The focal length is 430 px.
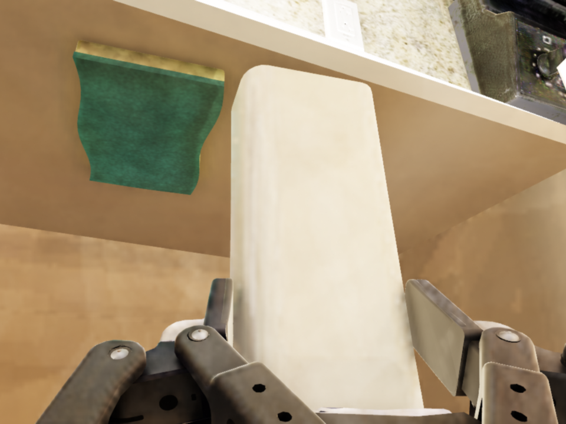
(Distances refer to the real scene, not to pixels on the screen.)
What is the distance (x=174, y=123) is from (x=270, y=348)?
14.8 cm

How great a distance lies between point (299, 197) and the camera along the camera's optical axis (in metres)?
0.16

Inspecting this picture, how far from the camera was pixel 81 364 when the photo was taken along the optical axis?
0.10m

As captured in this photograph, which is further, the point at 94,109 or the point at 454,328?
the point at 94,109

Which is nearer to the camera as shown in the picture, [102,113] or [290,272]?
[290,272]

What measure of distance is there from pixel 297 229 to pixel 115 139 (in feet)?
0.48

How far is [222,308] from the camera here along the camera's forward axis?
0.424 ft

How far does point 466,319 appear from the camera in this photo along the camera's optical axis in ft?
0.43

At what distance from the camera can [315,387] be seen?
131 mm

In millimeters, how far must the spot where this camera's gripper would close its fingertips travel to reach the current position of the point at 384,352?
33

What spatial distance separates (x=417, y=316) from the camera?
15.2 cm

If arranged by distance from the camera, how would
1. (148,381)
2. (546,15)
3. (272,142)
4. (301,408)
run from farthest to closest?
(546,15), (272,142), (148,381), (301,408)

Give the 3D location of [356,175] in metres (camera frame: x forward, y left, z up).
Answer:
(0.173, -0.029, 0.015)

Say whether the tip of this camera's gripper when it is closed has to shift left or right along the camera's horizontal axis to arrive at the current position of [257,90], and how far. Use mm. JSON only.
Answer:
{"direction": "left", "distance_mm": 23}

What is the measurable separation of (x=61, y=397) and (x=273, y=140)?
11.3cm

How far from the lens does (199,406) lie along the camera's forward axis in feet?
0.35

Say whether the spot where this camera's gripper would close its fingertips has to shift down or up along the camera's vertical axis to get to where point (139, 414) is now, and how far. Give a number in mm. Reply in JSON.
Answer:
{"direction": "down", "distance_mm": 17}

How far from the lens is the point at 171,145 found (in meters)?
0.25

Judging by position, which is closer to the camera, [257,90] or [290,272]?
[290,272]

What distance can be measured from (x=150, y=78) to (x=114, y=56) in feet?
0.06

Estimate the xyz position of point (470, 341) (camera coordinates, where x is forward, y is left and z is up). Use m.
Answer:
(0.125, -0.052, -0.036)

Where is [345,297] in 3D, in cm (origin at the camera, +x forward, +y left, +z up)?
(14.8, -2.1, -2.9)

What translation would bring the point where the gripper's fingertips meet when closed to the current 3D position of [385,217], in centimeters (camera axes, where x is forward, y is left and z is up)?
(0.4, -2.7, 3.0)

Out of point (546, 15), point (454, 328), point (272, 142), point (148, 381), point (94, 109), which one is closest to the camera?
point (148, 381)

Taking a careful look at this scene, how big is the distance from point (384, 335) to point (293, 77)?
110 mm

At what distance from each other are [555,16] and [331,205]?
0.98 meters

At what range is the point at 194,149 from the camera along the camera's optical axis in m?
0.26
